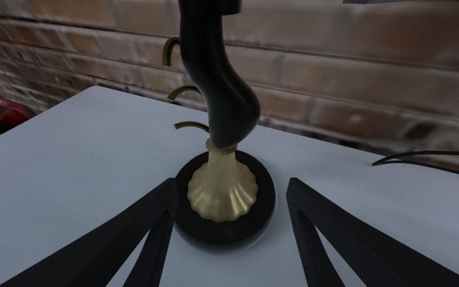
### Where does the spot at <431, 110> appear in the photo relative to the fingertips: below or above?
Above

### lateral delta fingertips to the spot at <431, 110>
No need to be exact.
27 cm to the right

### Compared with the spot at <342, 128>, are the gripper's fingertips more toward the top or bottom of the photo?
Bottom

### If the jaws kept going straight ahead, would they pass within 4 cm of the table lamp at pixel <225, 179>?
Nope

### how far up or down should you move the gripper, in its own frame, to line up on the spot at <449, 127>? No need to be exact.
3 cm down

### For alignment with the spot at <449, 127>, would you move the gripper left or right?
Right

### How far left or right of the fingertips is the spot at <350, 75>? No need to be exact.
17 cm to the right

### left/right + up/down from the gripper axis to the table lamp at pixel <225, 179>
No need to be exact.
1 cm to the left; 5 cm down

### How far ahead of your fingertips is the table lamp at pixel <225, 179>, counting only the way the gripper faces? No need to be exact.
About 6 cm

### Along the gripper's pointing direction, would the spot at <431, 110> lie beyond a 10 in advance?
Nope

